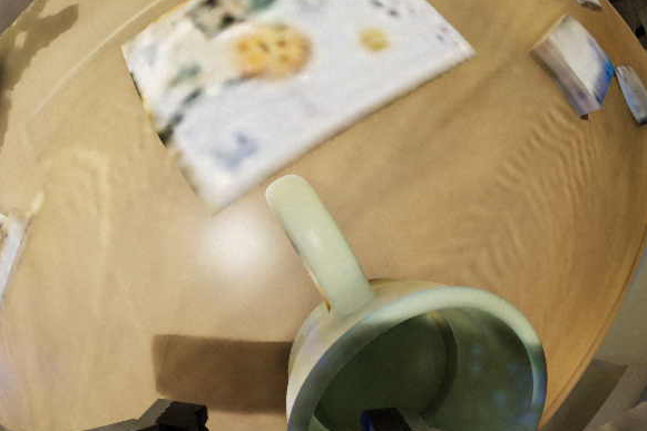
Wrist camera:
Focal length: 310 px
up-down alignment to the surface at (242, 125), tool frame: 127 millimetres up.
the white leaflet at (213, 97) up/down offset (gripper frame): 146 millimetres up.
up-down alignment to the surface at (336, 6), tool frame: 226 millimetres up.
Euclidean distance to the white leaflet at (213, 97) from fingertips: 171 millimetres.
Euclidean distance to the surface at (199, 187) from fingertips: 129 millimetres.
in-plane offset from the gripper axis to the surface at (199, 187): 48 millimetres left, 91 millimetres up.
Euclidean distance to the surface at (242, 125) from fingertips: 151 millimetres.
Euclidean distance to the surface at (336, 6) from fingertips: 241 millimetres.
